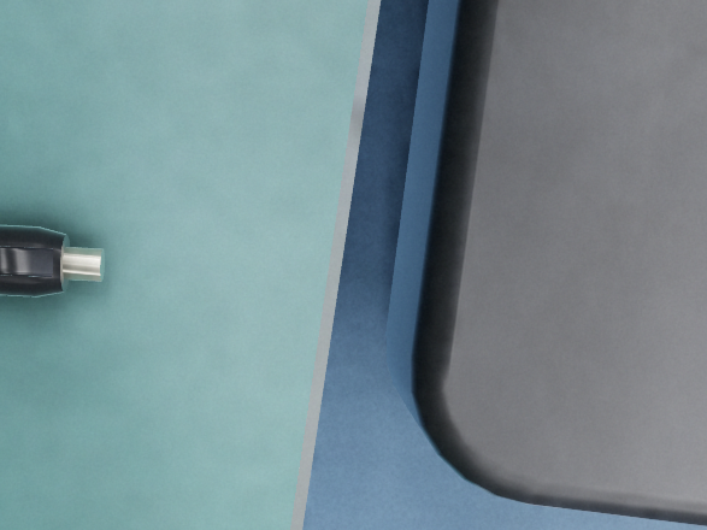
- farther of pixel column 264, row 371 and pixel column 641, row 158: pixel column 641, row 158
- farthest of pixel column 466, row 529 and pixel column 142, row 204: pixel column 466, row 529
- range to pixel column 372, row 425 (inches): 37.6
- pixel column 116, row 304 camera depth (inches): 7.9
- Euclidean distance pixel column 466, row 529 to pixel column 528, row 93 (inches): 17.2
